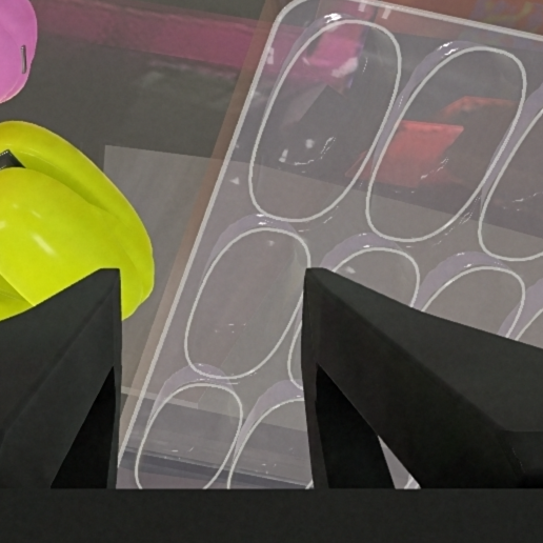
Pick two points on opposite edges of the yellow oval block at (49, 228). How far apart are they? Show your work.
True size: about 3.4 cm
Endpoints: (3, 276), (104, 174)
Apparent size = sqrt((104 - 3)^2 + (276 - 174)^2) = 144 px
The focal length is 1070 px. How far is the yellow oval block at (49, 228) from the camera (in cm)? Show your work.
Depth = focal length * true size / apparent size = 1070 * 3.4 / 144 = 25.3 cm
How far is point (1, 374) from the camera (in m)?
0.08
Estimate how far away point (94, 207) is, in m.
0.25
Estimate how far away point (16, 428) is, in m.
0.07
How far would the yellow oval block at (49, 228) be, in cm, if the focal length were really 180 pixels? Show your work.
Depth = focal length * true size / apparent size = 180 * 3.4 / 144 = 4.2 cm
